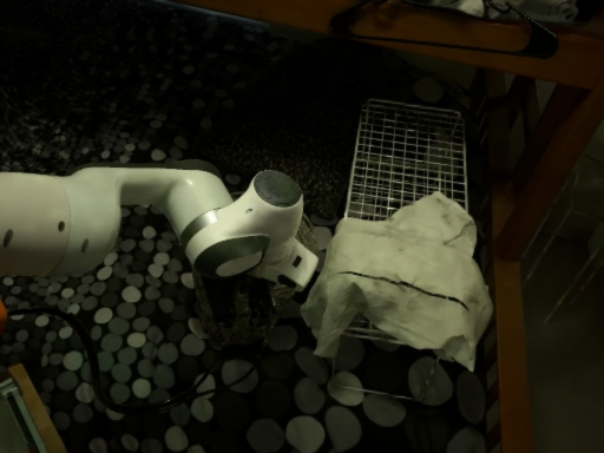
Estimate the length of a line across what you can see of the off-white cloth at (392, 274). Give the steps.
Real span ~ 31.0 cm
Edges: (323, 268), (484, 284)
Span in the image = sqrt((484 - 323)**2 + (284 - 268)**2) = 162 px
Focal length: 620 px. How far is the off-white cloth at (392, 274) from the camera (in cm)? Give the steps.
Depth = focal length * real span / span in the image = 620 * 31.0 / 162 = 118.6 cm
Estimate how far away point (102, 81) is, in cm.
199.4
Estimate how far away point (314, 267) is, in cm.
96.7
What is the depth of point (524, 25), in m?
1.114
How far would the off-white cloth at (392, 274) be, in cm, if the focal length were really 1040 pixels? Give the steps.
Depth = focal length * real span / span in the image = 1040 * 31.0 / 162 = 199.0 cm
